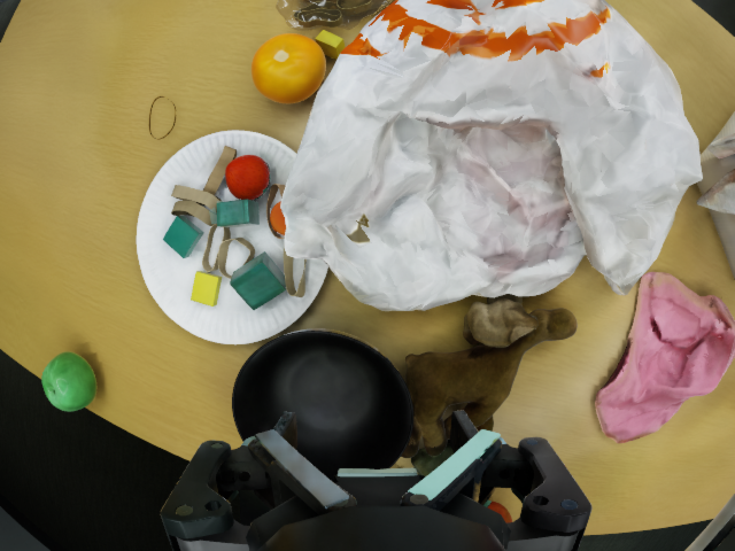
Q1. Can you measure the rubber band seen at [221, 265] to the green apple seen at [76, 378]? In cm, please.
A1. approximately 25.1 centimeters

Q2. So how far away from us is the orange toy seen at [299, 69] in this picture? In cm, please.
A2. approximately 29.9 centimeters

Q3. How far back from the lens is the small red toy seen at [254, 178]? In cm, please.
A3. approximately 32.4 centimeters

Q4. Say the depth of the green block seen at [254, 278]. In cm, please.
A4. approximately 33.3 centimeters

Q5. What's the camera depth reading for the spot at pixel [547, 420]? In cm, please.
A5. approximately 38.1 centimeters

